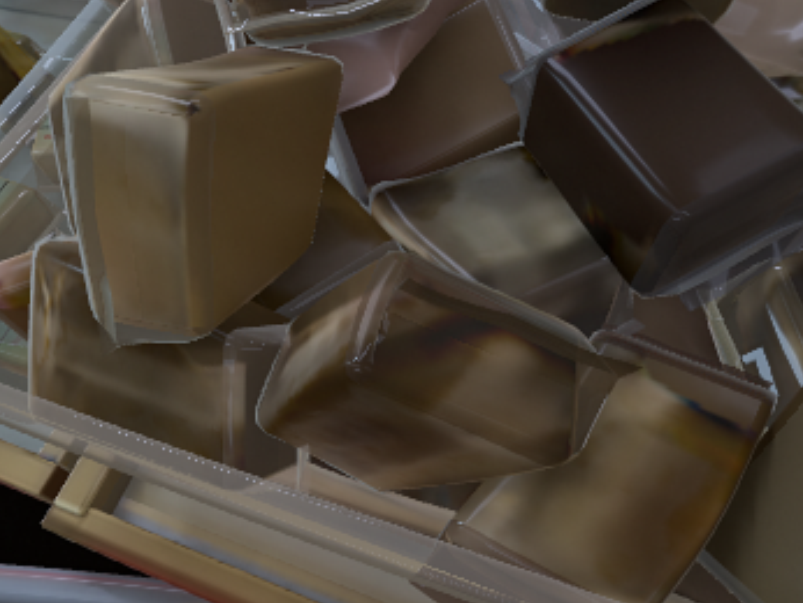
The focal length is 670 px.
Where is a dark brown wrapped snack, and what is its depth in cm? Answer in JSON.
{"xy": [648, 154], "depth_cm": 15.3}
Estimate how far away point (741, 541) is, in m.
0.146
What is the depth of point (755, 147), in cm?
15.1
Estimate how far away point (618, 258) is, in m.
0.169
